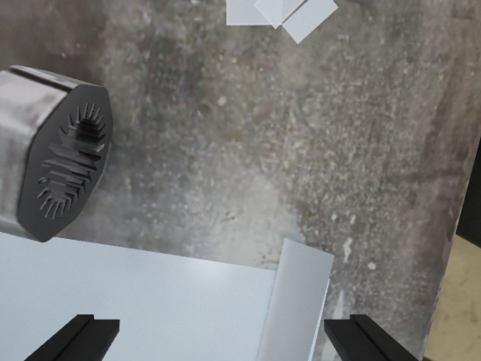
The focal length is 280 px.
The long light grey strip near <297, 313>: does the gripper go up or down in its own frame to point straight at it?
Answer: Down
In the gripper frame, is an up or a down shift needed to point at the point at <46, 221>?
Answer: Up
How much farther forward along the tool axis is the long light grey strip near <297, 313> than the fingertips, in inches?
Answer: Approx. 6.7in
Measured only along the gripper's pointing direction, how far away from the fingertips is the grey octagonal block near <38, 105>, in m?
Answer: Approx. 0.050m
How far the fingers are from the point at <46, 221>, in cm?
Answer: Approx. 12.9cm
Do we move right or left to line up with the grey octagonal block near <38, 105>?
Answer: Left
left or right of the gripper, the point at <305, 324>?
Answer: Right
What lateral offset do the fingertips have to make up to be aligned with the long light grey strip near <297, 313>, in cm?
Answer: Right 6.4cm
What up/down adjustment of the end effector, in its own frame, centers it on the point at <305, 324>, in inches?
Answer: Down 3.3in
